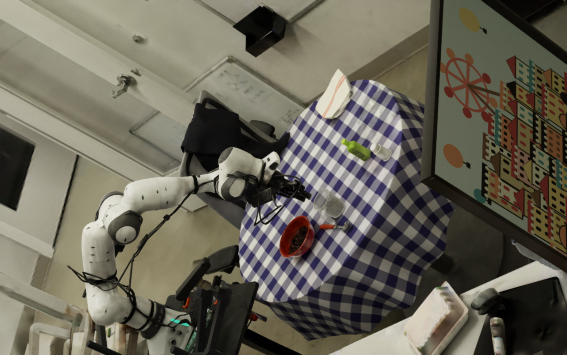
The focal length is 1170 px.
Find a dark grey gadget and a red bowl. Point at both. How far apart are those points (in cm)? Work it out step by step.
Dark grey gadget: at (479, 304), depth ≈ 315.0 cm
Red bowl: at (283, 240), depth ≈ 423.5 cm
Gap in the image plane ≈ 54.2 cm
Depth gap = 423.5 - 315.0 = 108.5 cm
Total distance = √(gap in the image plane² + depth gap²) = √(54.2² + 108.5²) = 121.3 cm
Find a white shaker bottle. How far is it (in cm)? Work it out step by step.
Position in the image: (377, 147)
Edges: (372, 144), (390, 157)
Apparent span = √((390 - 372)² + (157 - 144)²) = 22 px
Real span ≈ 7.9 cm
Depth = focal length · real span / apparent span = 1170 · 7.9 / 22 = 420.1 cm
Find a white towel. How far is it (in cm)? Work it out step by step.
Position in the image: (335, 104)
Edges: (324, 118), (347, 78)
Apparent span = √((347 - 324)² + (118 - 78)²) = 46 px
Real span ≈ 17.7 cm
Depth = focal length · real span / apparent span = 1170 · 17.7 / 46 = 450.2 cm
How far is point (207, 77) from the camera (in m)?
5.957
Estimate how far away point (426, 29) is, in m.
5.491
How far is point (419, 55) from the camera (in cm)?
560.1
